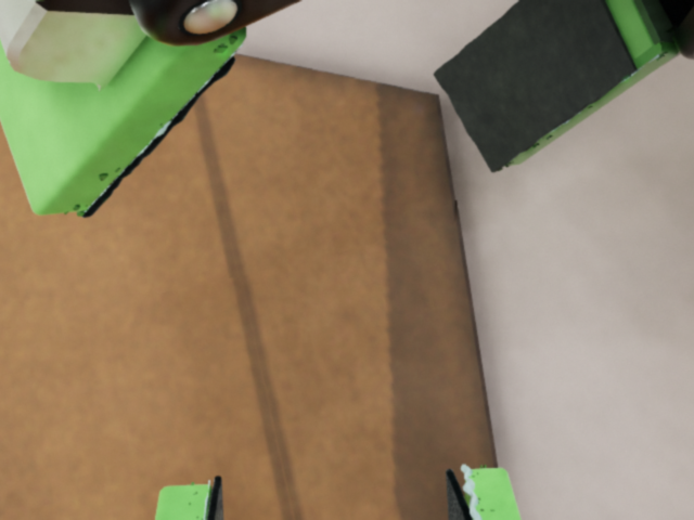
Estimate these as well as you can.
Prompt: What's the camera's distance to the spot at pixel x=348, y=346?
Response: 0.209 m

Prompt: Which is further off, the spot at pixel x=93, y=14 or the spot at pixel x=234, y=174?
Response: the spot at pixel x=234, y=174

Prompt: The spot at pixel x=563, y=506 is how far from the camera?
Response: 0.207 m

